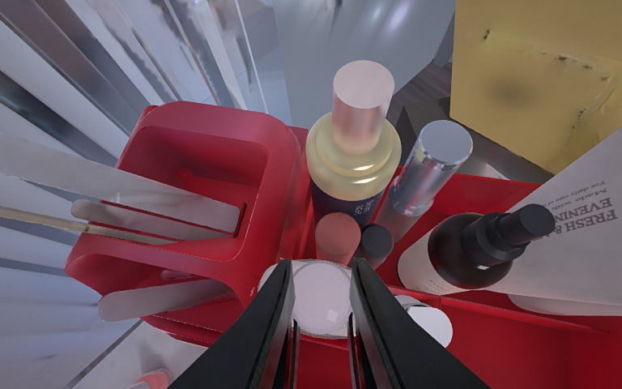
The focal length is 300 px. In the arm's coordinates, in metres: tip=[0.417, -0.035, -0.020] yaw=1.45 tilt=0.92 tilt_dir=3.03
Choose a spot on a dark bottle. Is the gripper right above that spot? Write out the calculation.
Dark bottle: at (445, 260)
Going straight down, the gripper lands at: (320, 280)
Gap right in the picture ≈ 0.067 m
Gap up in the picture ≈ 0.014 m
Picture right, in the arm's axes = (cos(yaw), sin(yaw)) = (cos(1.45), sin(1.45)) = (0.121, 0.993)
Picture up, in the arm's axes = (-sin(yaw), cos(yaw)) = (-0.993, 0.121)
Move = gap right × picture right + gap up × picture up = 0.067 × (0.121, 0.993) + 0.014 × (-0.993, 0.121) = (-0.006, 0.068) m
New position = tip + move = (0.417, -0.035) + (-0.006, 0.068) = (0.411, 0.033) m
Length of the move = √((-0.006)² + 0.068²) = 0.068 m
Lined up (within 0.02 m)? 0.068 ≥ 0.02, so no
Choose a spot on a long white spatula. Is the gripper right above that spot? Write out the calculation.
Long white spatula: at (86, 179)
Going straight down, the gripper lands at: (320, 280)
Gap right in the picture ≈ -0.130 m
Gap up in the picture ≈ 0.062 m
Picture right, in the arm's axes = (cos(yaw), sin(yaw)) = (cos(1.45), sin(1.45)) = (0.121, 0.993)
Picture up, in the arm's axes = (-sin(yaw), cos(yaw)) = (-0.993, 0.121)
Move = gap right × picture right + gap up × picture up = -0.130 × (0.121, 0.993) + 0.062 × (-0.993, 0.121) = (-0.077, -0.122) m
New position = tip + move = (0.417, -0.035) + (-0.077, -0.122) = (0.340, -0.157) m
Length of the move = √((-0.077)² + (-0.122)²) = 0.144 m
Lined up (within 0.02 m)? 0.144 ≥ 0.02, so no
